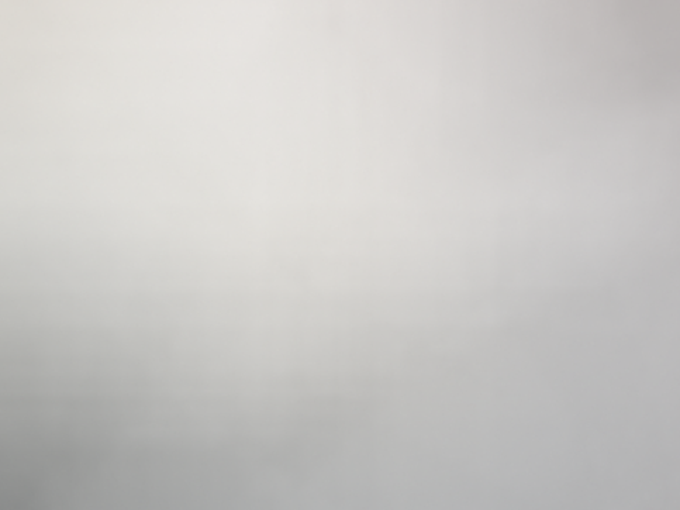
**Question:** How far away does the surface at [254, 40] sit from the point where this was shot (inches)? A rough figure will do.
**Answer:** 2 in

**Question:** How far away does the surface at [356, 140] sit from the point where this was shot (inches)? A rough figure will do.
**Answer:** 2 in

**Question:** How far away does the surface at [166, 200] sit from the point where this was shot (inches)? A rough figure will do.
**Answer:** 2 in

**Question:** How far away does the surface at [428, 176] sit from the point where this was shot (inches)? A rough figure will do.
**Answer:** 2 in

**Question:** How far away does the surface at [386, 131] sit from the point where this was shot (inches)? A rough figure will do.
**Answer:** 2 in

**Question:** How far away does the surface at [655, 467] sit from the point where this was shot (inches)? A rough figure will do.
**Answer:** 2 in

